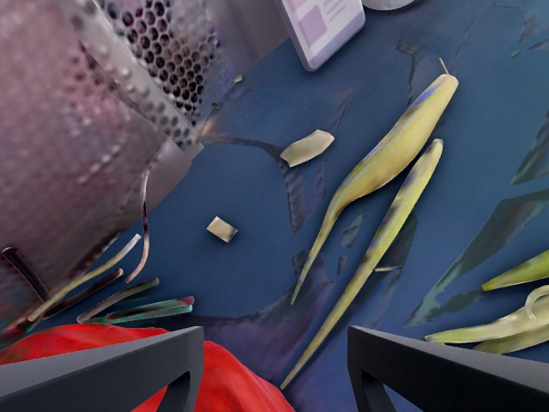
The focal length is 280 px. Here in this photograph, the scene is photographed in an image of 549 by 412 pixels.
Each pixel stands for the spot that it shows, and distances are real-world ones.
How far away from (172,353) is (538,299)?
0.207 metres

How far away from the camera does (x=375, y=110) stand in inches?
9.70

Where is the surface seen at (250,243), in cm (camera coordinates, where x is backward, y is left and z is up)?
(-23.5, 2.1, -3.2)

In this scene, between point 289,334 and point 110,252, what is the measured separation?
0.193 m

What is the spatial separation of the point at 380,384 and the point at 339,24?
291mm

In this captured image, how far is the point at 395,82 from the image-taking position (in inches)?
9.87

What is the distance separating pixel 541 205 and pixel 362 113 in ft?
0.472

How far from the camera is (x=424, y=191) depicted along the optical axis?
8.24 inches

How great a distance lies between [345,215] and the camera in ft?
0.721

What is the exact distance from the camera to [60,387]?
0.033 meters

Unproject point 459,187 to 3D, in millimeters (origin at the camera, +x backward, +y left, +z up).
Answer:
(-203, -135, 14)

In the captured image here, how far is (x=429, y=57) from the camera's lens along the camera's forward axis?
0.820ft

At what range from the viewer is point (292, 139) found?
0.260m

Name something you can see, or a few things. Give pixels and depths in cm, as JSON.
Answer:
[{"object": "slim husk", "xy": [412, 196], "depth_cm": 20.0}, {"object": "thin mottled stick", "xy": [141, 309], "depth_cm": 22.6}, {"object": "small beige block", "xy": [216, 228], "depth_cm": 24.0}, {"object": "dark curved rod", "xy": [153, 283], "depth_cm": 23.1}, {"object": "dark thin rod", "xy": [113, 274], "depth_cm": 24.4}, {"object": "yellow husk", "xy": [376, 175], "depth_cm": 20.9}]

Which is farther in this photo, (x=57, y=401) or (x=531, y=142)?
(x=531, y=142)

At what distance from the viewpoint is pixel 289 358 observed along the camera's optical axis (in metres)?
0.195

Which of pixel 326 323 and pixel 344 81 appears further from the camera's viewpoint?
pixel 344 81

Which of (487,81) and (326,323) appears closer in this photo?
(326,323)
